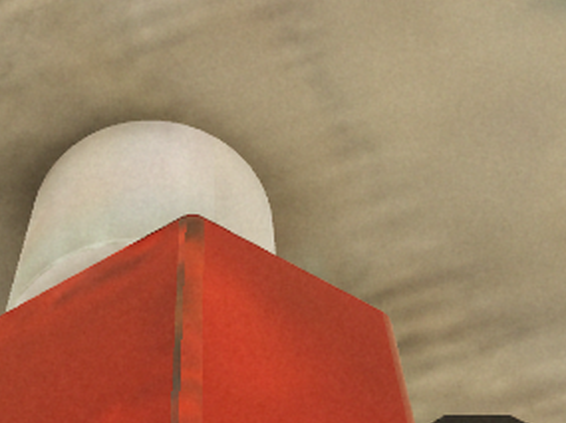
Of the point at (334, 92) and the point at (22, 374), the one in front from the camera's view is the point at (22, 374).
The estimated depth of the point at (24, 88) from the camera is 14.8 centimetres.
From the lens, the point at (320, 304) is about 12.0 centimetres away.
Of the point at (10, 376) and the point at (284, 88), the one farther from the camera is the point at (284, 88).
